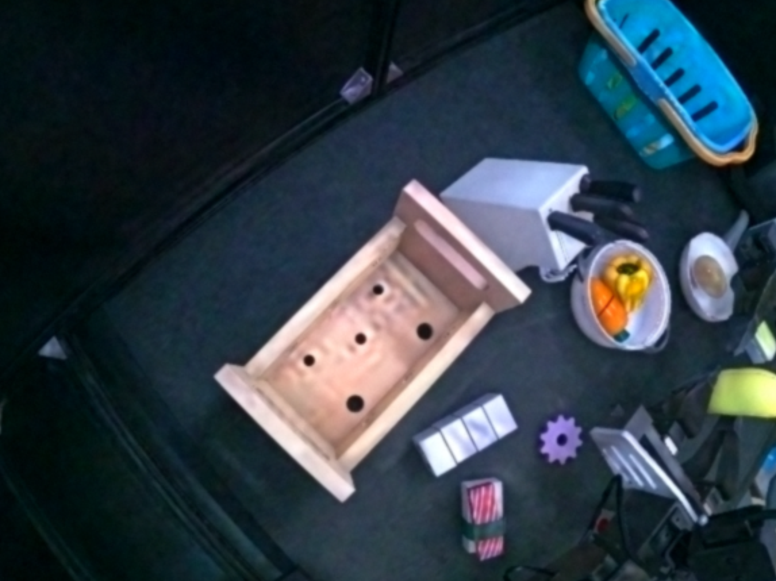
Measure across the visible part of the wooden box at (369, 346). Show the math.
Actual span ~ 20.1 cm
Edge pixels: (275, 441), (478, 239)
Apparent span = sqrt((478 - 275)**2 + (441 - 239)**2) = 286 px
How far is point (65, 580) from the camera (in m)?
0.335
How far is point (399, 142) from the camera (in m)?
0.471
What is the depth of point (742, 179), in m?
0.492
